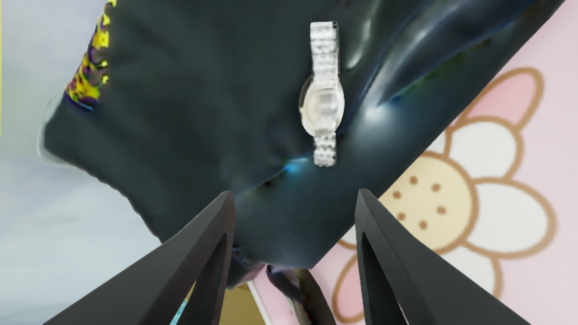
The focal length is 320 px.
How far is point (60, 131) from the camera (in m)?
0.216
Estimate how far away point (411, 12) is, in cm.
16.1
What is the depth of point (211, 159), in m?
0.209
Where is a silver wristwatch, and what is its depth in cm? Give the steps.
Position in the image: (318, 87)
Edges: (321, 22), (321, 166)
Size in pixels = 166 − 22 = 144 px
True size ≈ 7.8 cm
Distance = focal length × true size / size in pixels = 320 × 7.8 / 144 = 17.3 cm
